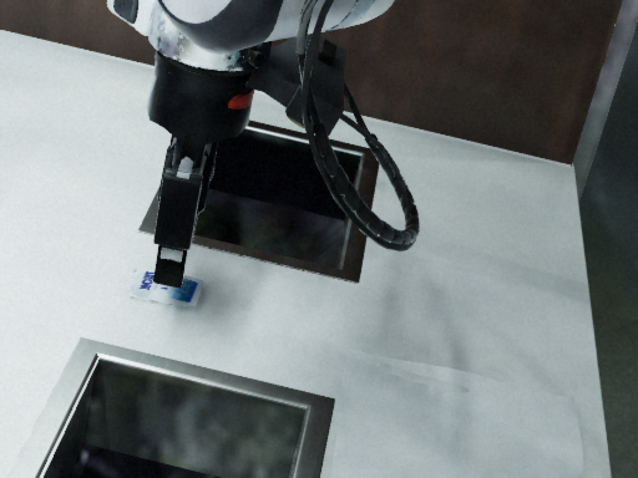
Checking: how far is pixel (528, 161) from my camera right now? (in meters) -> 1.6m
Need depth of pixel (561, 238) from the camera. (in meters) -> 1.4m
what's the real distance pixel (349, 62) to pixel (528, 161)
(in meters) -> 0.2m
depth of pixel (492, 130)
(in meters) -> 1.6m
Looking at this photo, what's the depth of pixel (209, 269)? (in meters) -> 1.2m
